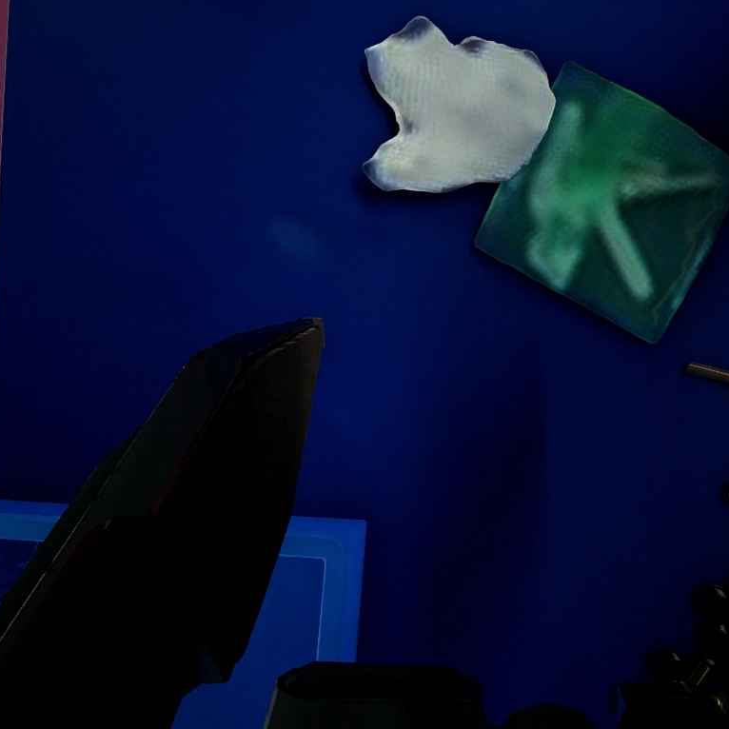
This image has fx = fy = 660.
| the green small packet lateral offset from jaws | 1.1 cm right. |
| sideways offset of the white tissue from fingertips | 1.7 cm left. |
| the green small packet approach depth from the gripper tips | 7.4 cm. |
| pixel (626, 142) distance (gripper tips) | 9.0 cm. |
| end effector to pixel (550, 94) axial | 8.8 cm. |
| the white tissue ahead of fingertips along the approach axis | 8.2 cm. |
